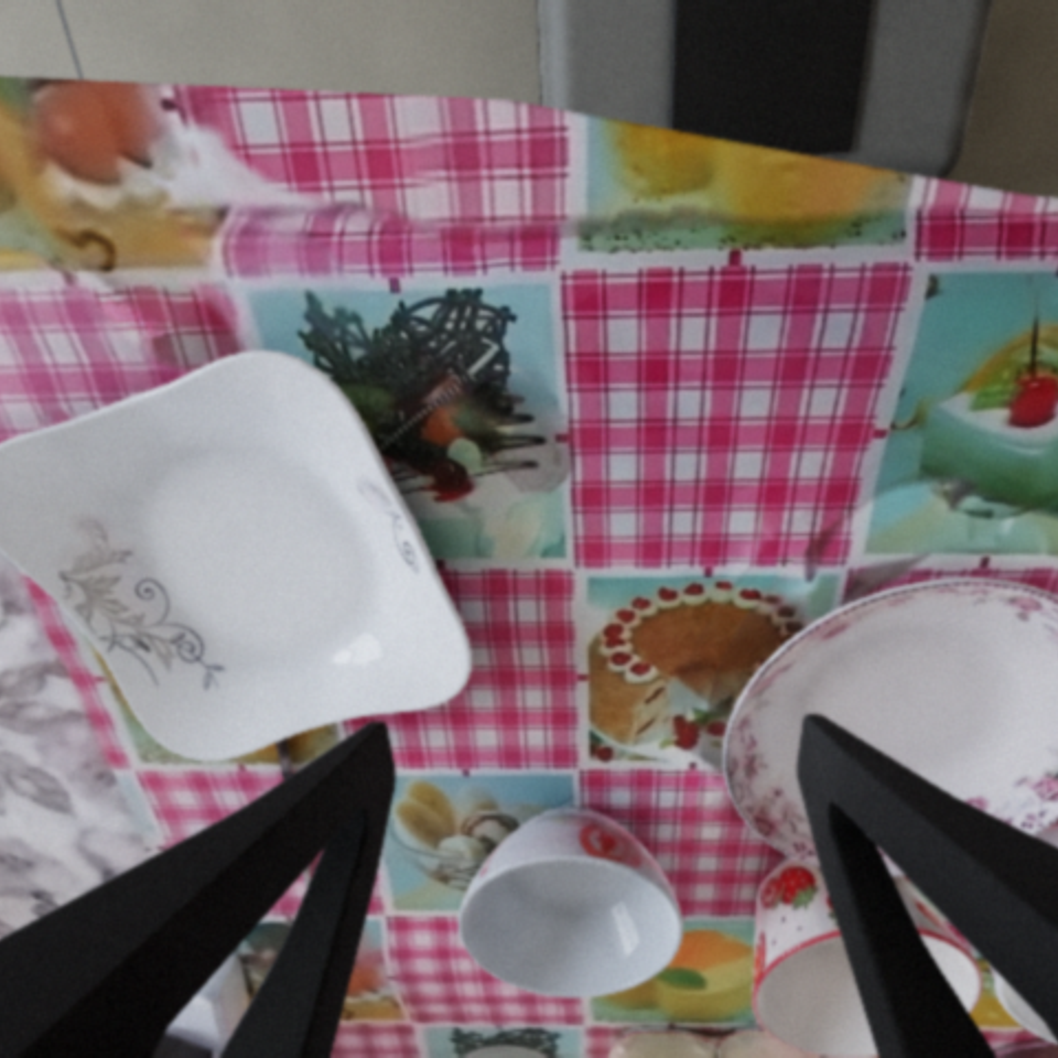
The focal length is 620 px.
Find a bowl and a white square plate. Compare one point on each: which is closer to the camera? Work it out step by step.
Bowl: at (516, 913), depth ~ 35.9 cm
White square plate: at (305, 618), depth ~ 29.5 cm
Comparison: 29.5 < 35.9
Closer: white square plate
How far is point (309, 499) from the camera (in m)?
0.268
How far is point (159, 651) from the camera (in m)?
0.292
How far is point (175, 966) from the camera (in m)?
0.059
